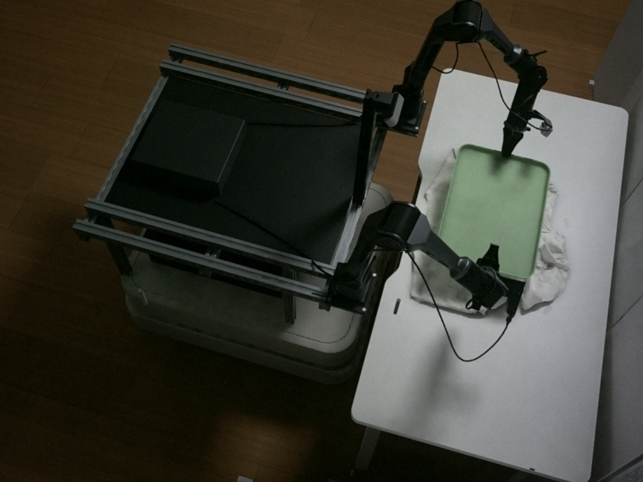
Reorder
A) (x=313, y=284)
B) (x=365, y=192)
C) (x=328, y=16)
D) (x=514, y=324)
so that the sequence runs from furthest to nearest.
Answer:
(x=328, y=16) > (x=313, y=284) > (x=365, y=192) > (x=514, y=324)

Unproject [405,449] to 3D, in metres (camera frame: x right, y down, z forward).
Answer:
(0.289, 0.715, 2.551)

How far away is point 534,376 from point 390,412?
0.38 m

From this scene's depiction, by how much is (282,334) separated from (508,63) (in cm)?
106.5

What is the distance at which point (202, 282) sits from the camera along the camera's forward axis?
8.035 ft

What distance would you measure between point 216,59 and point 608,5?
2207mm

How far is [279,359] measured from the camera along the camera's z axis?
2.51 meters

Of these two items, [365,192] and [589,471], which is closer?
[589,471]

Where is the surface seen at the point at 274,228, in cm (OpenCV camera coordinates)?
(-13.0, -3.6, 207.2)

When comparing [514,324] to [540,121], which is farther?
[540,121]

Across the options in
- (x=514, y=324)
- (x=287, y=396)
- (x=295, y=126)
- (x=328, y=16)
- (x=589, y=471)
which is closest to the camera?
(x=589, y=471)

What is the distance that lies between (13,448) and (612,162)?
7.058 ft

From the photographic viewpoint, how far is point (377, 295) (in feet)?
8.63

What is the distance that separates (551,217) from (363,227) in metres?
0.77

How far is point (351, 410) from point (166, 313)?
87.0cm

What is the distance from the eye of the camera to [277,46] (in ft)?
11.21

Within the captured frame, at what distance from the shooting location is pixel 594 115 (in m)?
2.31

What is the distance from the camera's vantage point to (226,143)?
2.12 m

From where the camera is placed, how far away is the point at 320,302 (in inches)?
77.53

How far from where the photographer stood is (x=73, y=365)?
266.6 centimetres

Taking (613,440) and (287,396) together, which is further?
(287,396)

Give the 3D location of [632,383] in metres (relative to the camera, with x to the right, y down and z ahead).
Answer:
(0.739, 0.338, 1.768)

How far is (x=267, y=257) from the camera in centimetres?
200.1
